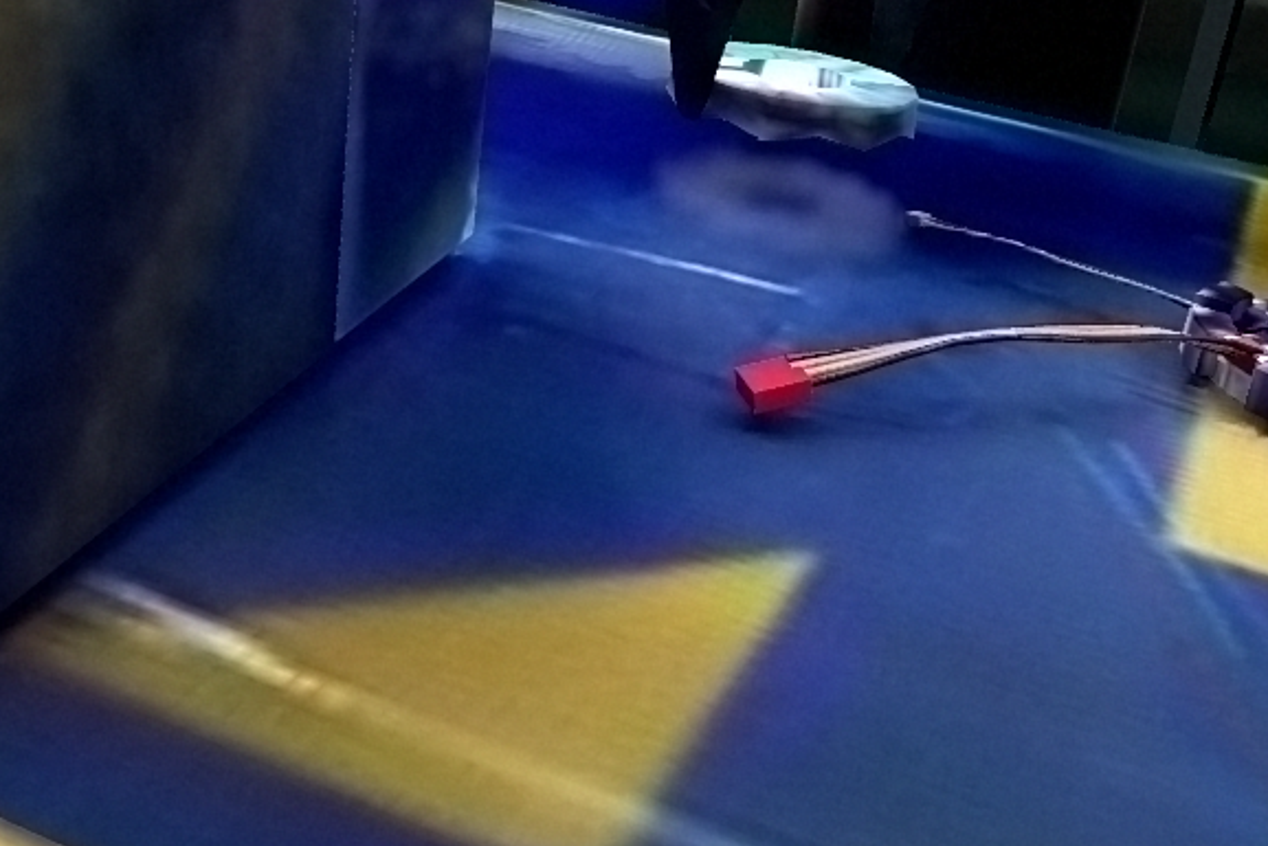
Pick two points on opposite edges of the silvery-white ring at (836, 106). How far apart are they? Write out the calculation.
Physical size ≈ 5.1 cm
Edge pixels: (712, 84), (916, 118)
Size in the image = √((916 − 712)² + (118 − 84)²) = 207 px
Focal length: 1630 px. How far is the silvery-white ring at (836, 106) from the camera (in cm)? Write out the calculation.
Depth = focal length × physical size ÷ size in the image = 1630 × 5.1 ÷ 207 = 40.2 cm
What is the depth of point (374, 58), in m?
0.26
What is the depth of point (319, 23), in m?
0.24
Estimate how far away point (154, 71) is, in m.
0.20
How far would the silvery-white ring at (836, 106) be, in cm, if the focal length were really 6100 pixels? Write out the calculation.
Depth = focal length × physical size ÷ size in the image = 6100 × 5.1 ÷ 207 = 150.3 cm
